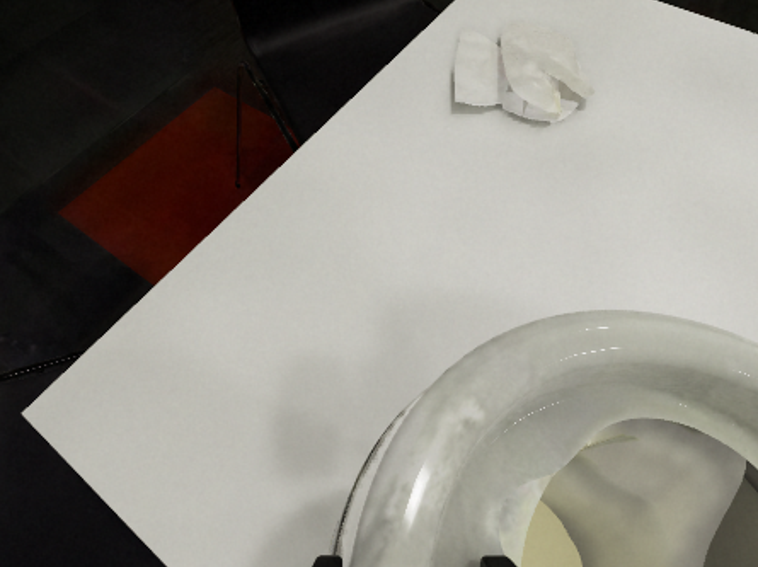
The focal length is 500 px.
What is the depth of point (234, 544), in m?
0.307
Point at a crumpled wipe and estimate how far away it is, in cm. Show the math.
Position in the image: (549, 65)
Opposite edges: (456, 52), (590, 84)
Span in the image = sqrt((590 - 456)^2 + (84 - 52)^2) = 138 px
True span ≈ 14.1 cm
Depth = focal length * true span / span in the image = 500 * 14.1 / 138 = 51.1 cm
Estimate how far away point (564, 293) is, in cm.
39.6
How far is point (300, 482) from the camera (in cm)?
32.5
